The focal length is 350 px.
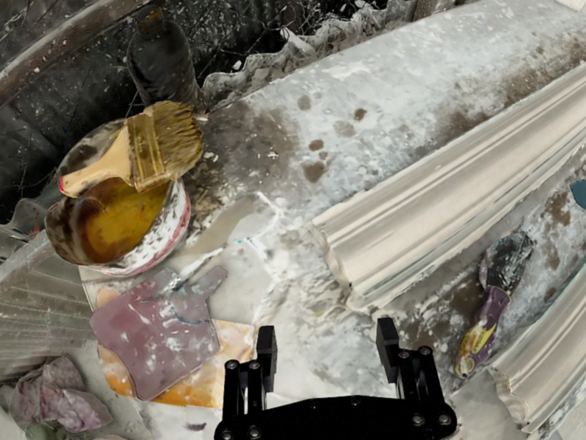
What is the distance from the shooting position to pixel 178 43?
0.995ft

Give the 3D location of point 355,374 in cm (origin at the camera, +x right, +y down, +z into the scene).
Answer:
(5.9, 14.9, 30.5)

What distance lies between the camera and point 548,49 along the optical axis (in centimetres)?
43.5

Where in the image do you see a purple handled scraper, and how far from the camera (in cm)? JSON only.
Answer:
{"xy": [497, 261], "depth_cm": 32.1}

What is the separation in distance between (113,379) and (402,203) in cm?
35.9

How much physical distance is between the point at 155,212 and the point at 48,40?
0.333m

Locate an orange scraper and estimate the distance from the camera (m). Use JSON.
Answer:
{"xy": [204, 381], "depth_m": 0.307}

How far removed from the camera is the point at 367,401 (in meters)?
0.119

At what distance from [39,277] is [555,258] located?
861 mm

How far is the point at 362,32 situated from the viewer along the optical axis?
53.7 centimetres

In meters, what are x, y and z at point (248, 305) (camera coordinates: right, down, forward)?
(-0.045, 0.084, 0.334)

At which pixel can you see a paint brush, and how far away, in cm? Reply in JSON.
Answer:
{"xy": [137, 148], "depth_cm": 30.3}

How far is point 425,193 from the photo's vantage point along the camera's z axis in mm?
339

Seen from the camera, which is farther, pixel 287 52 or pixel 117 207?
pixel 287 52

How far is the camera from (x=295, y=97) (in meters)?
0.413

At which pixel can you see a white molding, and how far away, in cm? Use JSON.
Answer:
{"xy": [537, 143], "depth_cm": 34.6}

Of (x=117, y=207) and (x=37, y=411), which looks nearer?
(x=117, y=207)

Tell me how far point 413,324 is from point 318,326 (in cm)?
9.4

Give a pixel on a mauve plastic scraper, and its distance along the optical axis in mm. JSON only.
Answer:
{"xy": [174, 321], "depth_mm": 325}

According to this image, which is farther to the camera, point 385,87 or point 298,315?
point 385,87

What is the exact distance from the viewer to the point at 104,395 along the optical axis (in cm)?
94.4

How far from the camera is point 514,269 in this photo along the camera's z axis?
31.4cm
